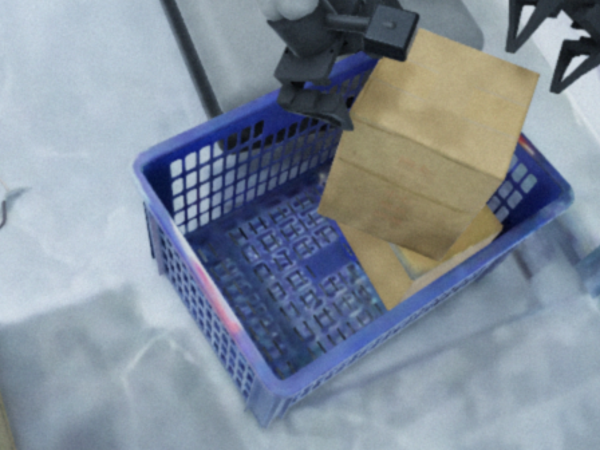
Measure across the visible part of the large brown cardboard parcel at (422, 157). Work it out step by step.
Real size: about 28.5 cm
Edges: (390, 242), (465, 45)
Size in the image = sqrt((465 - 390)^2 + (242 - 45)^2) = 211 px
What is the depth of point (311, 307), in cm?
103.1
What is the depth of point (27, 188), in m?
1.064
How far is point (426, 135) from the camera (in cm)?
73.8
